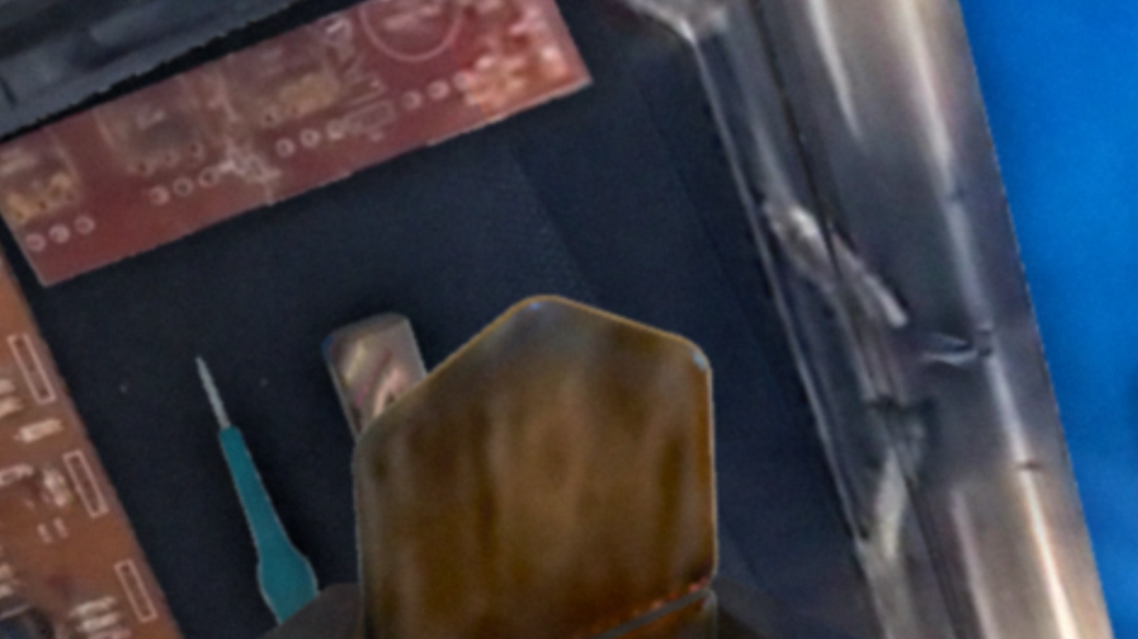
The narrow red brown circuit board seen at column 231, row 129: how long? It's 108mm long.
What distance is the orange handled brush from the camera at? Around 99mm.
